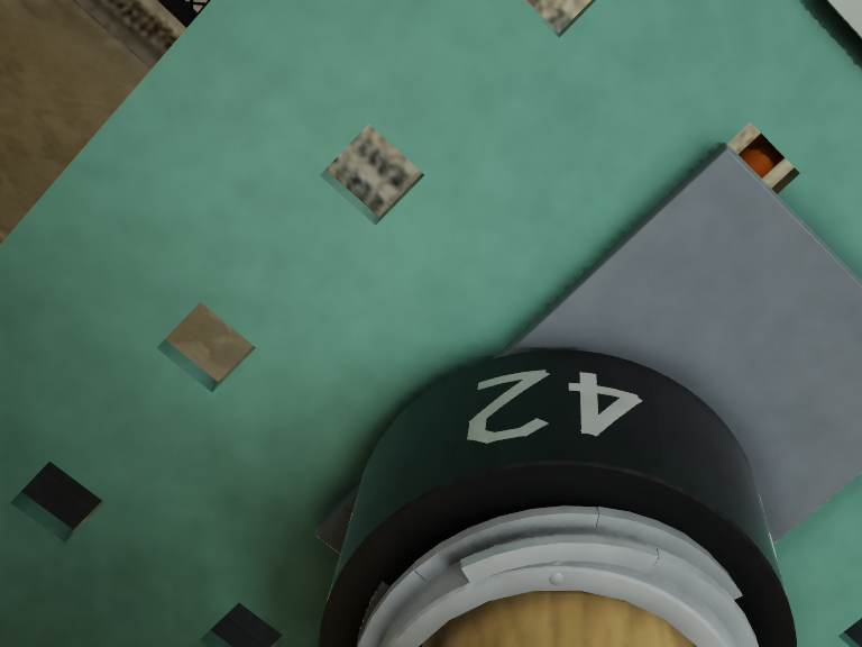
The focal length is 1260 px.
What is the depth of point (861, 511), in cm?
15.9
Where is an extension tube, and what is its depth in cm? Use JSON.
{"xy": [559, 518], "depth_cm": 12.0}
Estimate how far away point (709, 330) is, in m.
0.146
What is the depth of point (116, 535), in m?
0.160
